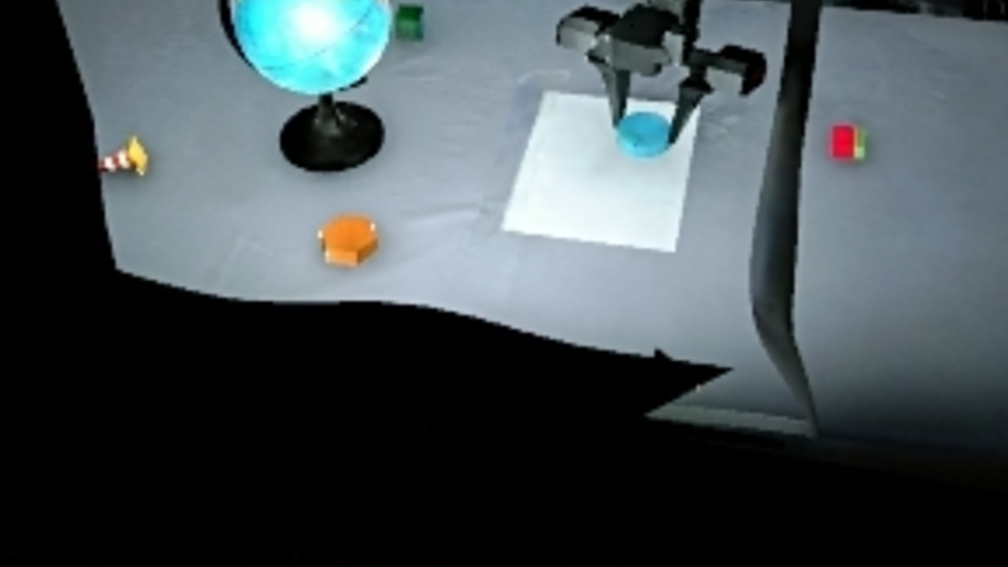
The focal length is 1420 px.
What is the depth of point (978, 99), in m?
1.44
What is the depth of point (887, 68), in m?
1.47
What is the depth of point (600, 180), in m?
1.34
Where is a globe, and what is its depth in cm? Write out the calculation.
Position in the image: (330, 19)
Edges: (263, 73), (391, 13)
Span in the image = √((391 − 263)² + (73 − 13)²) = 141 px
True span ≈ 12.5 cm
Distance = focal length × true span ÷ span in the image = 1420 × 12.5 ÷ 141 = 125.9 cm
